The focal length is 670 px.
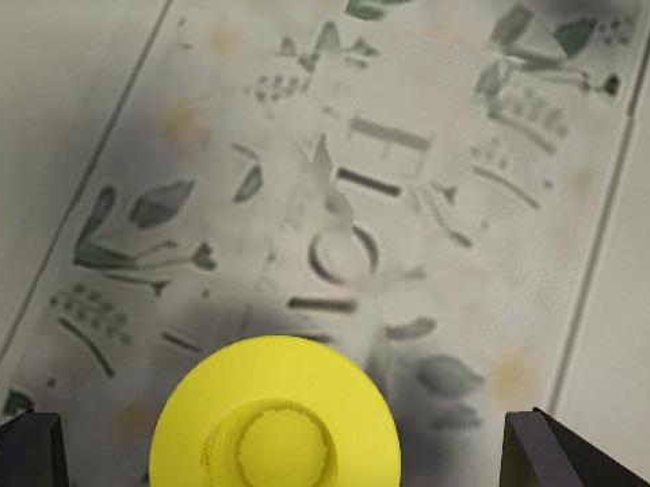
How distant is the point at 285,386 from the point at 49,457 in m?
0.042

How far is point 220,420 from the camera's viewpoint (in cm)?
11.1

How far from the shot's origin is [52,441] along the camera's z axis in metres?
0.114

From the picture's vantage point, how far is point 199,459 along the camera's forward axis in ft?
0.359

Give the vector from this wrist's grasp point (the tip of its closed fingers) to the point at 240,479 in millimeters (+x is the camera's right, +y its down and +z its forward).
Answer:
(-9, 5, -4)

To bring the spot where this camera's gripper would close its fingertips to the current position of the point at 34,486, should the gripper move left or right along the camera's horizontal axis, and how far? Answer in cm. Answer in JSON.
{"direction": "left", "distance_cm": 3.9}

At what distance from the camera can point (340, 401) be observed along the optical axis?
111 millimetres

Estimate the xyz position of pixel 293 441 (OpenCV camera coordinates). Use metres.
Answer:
(-0.006, 0.038, 0.128)

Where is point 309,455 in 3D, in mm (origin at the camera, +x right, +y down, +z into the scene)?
(-3, 41, 127)

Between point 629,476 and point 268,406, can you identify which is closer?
point 629,476

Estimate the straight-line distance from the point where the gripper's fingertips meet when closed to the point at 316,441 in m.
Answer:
0.006

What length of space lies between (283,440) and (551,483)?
0.169ft

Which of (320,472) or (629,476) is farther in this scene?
(320,472)

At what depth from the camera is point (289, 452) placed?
0.419 feet

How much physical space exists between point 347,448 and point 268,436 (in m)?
0.024

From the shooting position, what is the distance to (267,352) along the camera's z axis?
11.3 centimetres

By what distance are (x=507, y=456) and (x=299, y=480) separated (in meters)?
0.039

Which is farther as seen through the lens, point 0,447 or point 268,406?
point 268,406

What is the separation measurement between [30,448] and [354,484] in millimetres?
52

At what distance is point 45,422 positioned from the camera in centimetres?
11.3

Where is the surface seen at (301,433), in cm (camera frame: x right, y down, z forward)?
(-0.5, 3.7, 12.8)

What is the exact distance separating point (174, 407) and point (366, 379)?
0.106 ft

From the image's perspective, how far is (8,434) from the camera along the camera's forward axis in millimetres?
110

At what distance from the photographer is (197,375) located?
0.113m
